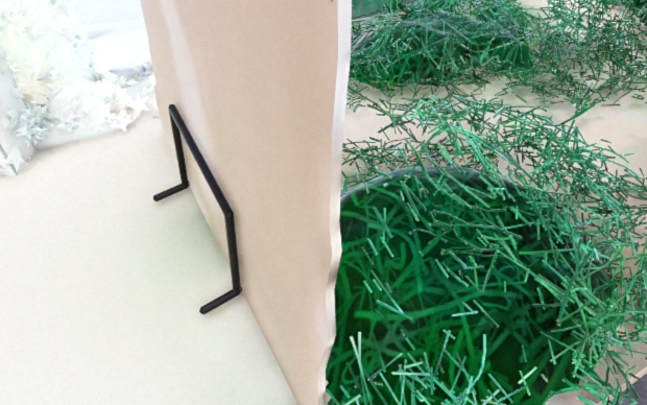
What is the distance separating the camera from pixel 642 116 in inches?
26.93

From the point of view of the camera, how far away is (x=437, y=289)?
39.7 cm

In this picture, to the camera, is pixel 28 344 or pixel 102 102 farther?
pixel 102 102

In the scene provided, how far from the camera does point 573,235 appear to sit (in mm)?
372

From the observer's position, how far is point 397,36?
0.750 m

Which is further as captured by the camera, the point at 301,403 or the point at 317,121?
the point at 301,403

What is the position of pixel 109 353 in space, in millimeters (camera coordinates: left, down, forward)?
(160, 113, 409)

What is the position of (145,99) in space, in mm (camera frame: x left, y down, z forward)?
(205, -118, 640)

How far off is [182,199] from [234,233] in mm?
154

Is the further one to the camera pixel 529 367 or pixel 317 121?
pixel 529 367

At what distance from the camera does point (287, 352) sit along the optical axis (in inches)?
14.48

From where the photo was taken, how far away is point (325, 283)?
0.258m

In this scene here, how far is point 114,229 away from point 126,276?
61 mm

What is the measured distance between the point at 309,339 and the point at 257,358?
0.116m

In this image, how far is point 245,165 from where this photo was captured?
0.330 m

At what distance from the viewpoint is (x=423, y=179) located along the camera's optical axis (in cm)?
45.3

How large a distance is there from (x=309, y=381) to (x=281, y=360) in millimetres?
60

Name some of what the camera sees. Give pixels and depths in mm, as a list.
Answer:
- black wire stand (231,237): 406 mm
- beige divider panel (214,23): 304 mm
